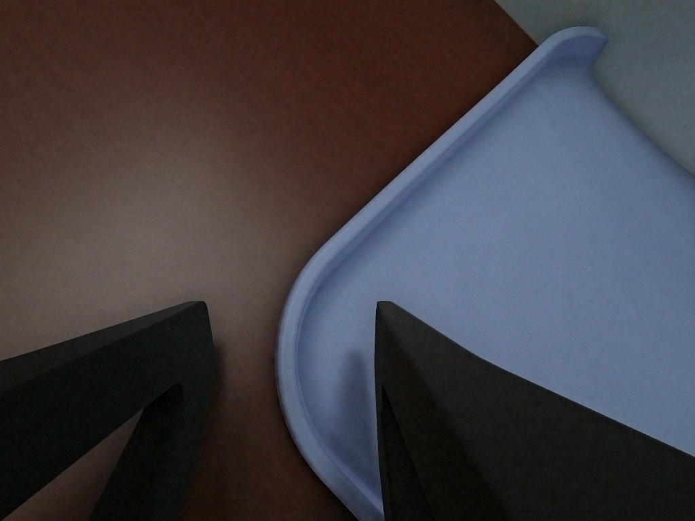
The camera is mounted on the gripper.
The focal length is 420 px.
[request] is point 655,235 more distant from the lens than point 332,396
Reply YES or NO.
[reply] YES
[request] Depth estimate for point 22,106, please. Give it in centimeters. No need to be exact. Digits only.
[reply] 10
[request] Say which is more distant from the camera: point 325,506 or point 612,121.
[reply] point 612,121
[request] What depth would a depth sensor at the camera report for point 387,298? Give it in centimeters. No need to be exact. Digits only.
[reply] 11
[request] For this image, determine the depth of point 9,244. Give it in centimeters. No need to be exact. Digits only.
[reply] 9
